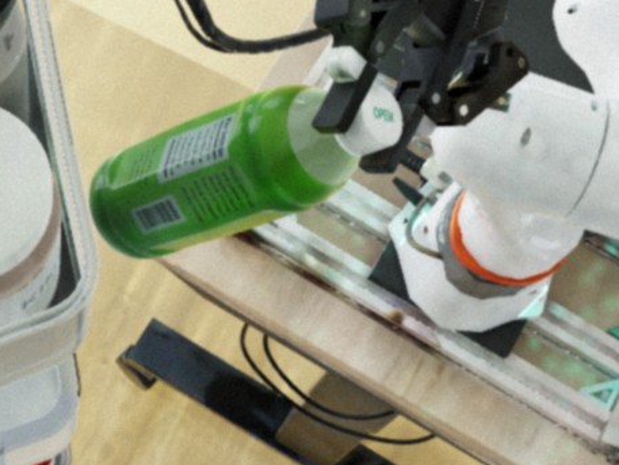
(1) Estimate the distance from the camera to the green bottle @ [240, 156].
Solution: The distance from the camera to the green bottle @ [240, 156] is 68 cm.
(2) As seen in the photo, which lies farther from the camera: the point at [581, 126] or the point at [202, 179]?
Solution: Of the point at [581, 126] and the point at [202, 179], the one farther from the camera is the point at [581, 126].
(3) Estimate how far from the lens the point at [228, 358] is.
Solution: The distance from the camera to the point at [228, 358] is 219 cm.
